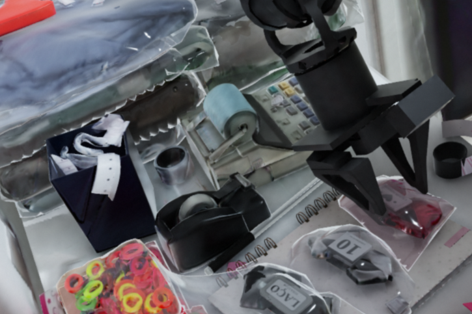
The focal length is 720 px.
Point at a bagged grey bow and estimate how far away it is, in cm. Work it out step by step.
Pixel: (323, 266)
Opposite edges: (322, 293), (350, 224)
Size in pixels = √((350 - 322)² + (293 - 224)²) = 74 px
Actual size ≈ 6.8 cm
Depth = focal length · actual size / size in pixels = 720 · 6.8 / 74 = 66.2 cm
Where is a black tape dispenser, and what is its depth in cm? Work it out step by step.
Pixel: (189, 230)
Opposite edges: (162, 247), (258, 192)
Size in pixels = √((258 - 162)² + (247 - 192)²) = 111 px
Actual size ≈ 10.9 cm
Depth = focal length · actual size / size in pixels = 720 · 10.9 / 111 = 70.7 cm
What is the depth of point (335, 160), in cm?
60.6
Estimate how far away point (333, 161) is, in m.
0.606
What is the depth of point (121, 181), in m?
0.692
